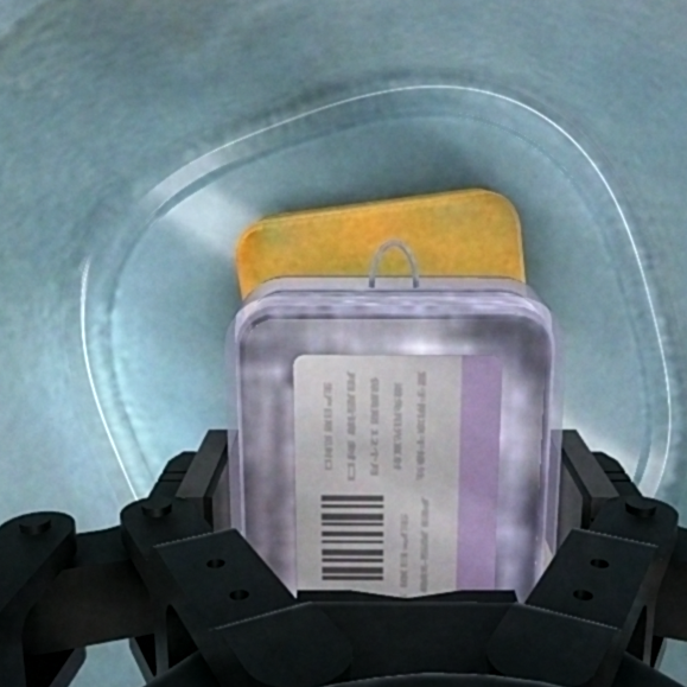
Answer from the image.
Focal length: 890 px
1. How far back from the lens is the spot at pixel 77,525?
Roughly 25 cm.
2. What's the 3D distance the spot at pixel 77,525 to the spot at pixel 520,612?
Roughly 18 cm.
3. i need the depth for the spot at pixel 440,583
Maybe 18 cm.
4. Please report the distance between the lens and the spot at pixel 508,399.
17 cm.
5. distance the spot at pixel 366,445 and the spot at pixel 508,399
About 3 cm apart.
